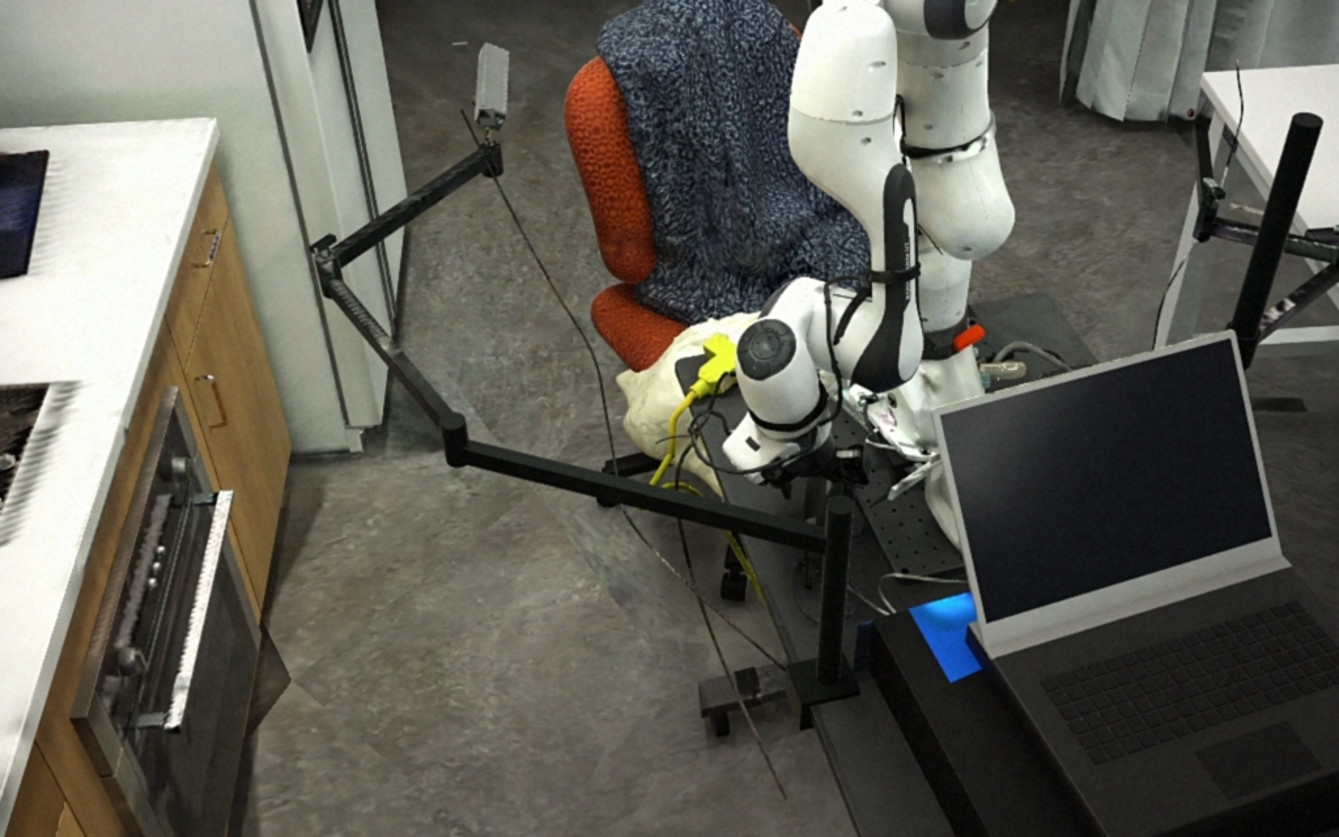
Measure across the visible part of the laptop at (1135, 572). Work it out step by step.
Physical size ≈ 49.7 cm
Edge pixels: (1082, 369), (1205, 833)
Size in the image = √((1205 − 1082)² + (833 − 369)²) = 480 px
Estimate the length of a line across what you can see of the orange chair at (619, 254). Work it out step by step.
Physical size ≈ 50.5 cm
Edge pixels: (571, 81), (651, 366)
Size in the image = √((651 − 571)² + (366 − 81)²) = 296 px
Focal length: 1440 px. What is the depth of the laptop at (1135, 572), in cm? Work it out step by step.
Depth = focal length × physical size / size in the image = 1440 × 49.7 / 480 = 149.1 cm
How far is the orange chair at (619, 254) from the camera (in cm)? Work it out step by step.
Depth = focal length × physical size / size in the image = 1440 × 50.5 / 296 = 245.7 cm
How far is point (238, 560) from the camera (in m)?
2.474
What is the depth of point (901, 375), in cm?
159.8
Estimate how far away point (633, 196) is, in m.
2.486
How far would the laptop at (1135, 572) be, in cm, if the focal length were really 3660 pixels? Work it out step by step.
Depth = focal length × physical size / size in the image = 3660 × 49.7 / 480 = 379.0 cm
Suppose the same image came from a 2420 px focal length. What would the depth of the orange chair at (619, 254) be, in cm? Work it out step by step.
Depth = focal length × physical size / size in the image = 2420 × 50.5 / 296 = 412.9 cm
